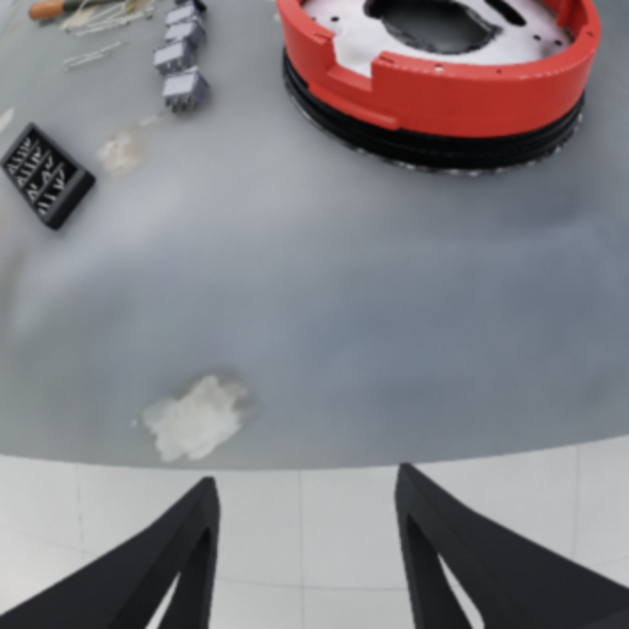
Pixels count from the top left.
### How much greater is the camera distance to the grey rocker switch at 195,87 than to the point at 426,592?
The grey rocker switch at 195,87 is 0.190 m farther back.

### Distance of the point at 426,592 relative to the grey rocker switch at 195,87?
It's about 0.330 m.

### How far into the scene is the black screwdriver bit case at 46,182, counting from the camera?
0.282 m, roughly.

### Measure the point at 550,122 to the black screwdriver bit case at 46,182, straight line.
About 0.378 m.

